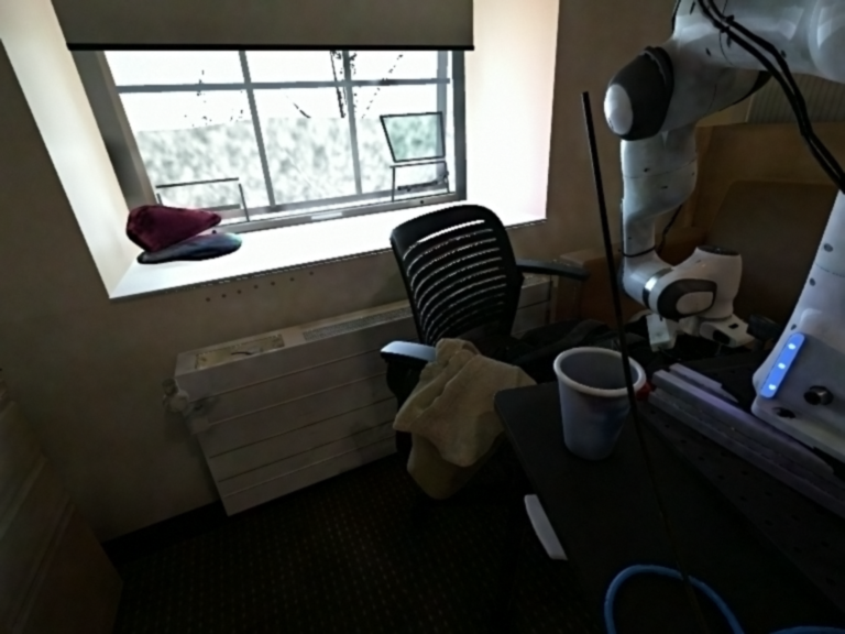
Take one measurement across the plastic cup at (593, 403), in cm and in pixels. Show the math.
Physical size ≈ 12.0 cm
Edge pixels: (585, 346), (602, 458)
Size in pixels = sqrt((602 - 585)^2 + (458 - 346)^2) = 113 px
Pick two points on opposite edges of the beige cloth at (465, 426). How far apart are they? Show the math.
Physical size ≈ 18.4 cm
Edge pixels: (409, 395), (499, 445)
Size in pixels = sqrt((499 - 409)^2 + (445 - 395)^2) = 103 px
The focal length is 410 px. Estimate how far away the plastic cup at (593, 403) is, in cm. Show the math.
Distance = focal length * physical size / size in pixels = 410 * 12.0 / 113 = 43.5 cm
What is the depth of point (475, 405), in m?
0.628
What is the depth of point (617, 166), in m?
1.388
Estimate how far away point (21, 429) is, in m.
0.794
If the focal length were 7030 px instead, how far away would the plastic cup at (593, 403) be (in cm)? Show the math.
Distance = focal length * physical size / size in pixels = 7030 * 12.0 / 113 = 746.5 cm
